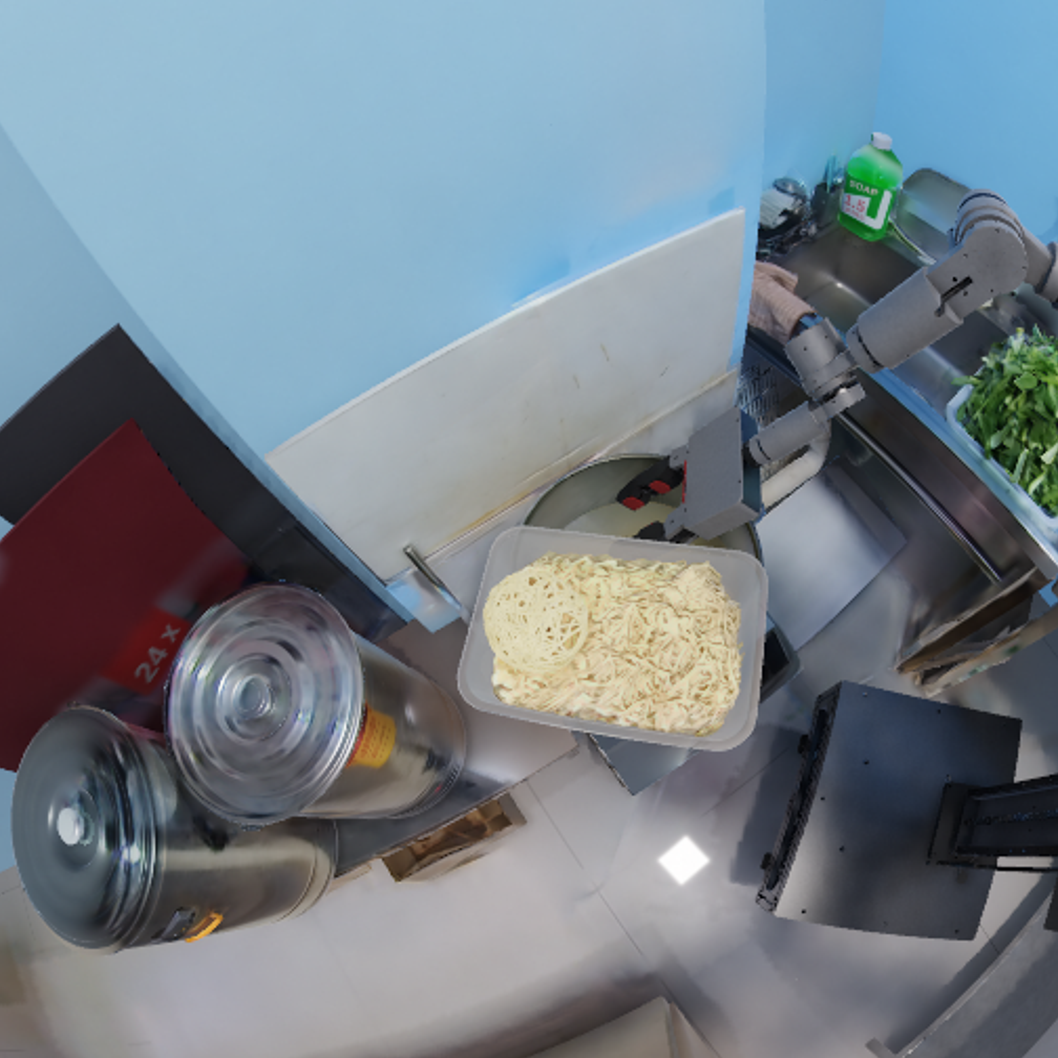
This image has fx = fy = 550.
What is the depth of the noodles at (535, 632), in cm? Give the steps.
Real span: about 13.5 cm
Opposite edges: (535, 570), (535, 673)
Span in pixels = 673 - 570 = 103 px
Distance from the camera = focal length * real span / span in pixels = 550 * 13.5 / 103 = 72.1 cm
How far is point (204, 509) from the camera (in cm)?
74.4
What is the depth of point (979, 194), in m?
0.38
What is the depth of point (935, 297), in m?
0.41
